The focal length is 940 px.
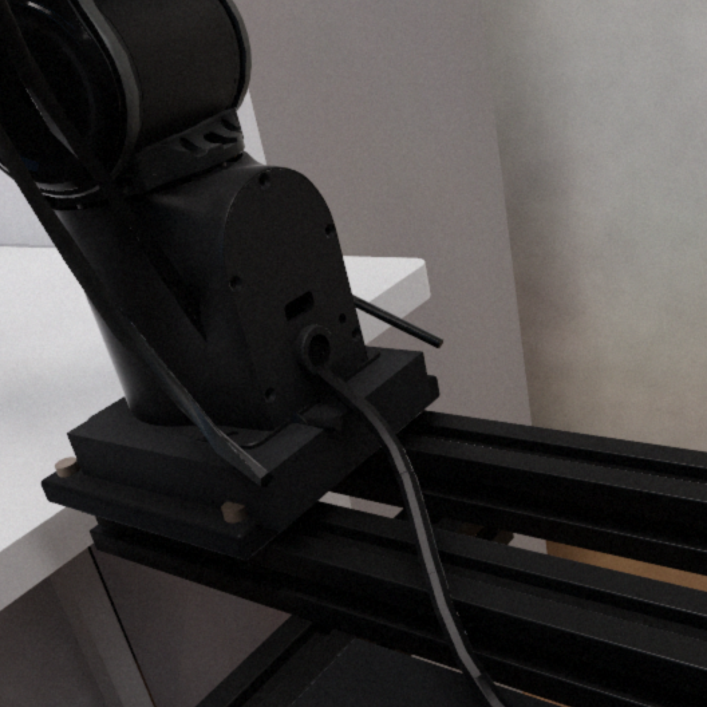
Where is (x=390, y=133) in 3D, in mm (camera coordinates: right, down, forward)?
(35, -203, 907)

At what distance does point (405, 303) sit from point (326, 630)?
34.6 centimetres

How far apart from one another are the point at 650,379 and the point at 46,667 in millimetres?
934

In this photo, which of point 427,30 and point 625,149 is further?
point 625,149

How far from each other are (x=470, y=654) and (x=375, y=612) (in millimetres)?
51

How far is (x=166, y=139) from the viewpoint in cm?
32.0

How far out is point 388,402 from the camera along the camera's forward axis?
0.350 m

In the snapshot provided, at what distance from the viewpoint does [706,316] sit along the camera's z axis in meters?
1.292

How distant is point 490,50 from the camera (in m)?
1.332

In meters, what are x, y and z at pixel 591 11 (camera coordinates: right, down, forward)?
(0.300, -0.425, 1.227)

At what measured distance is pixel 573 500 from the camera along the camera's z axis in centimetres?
32.0

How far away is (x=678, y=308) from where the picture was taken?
1.313 meters

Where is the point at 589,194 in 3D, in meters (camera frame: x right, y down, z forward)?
(0.329, -0.217, 1.327)

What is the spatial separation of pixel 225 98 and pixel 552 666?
0.231 meters

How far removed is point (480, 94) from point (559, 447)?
77.5 centimetres

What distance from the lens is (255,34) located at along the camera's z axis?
0.747 meters

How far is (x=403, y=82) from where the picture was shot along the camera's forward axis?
921mm

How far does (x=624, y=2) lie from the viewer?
1.198m

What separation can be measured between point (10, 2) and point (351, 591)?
201 millimetres
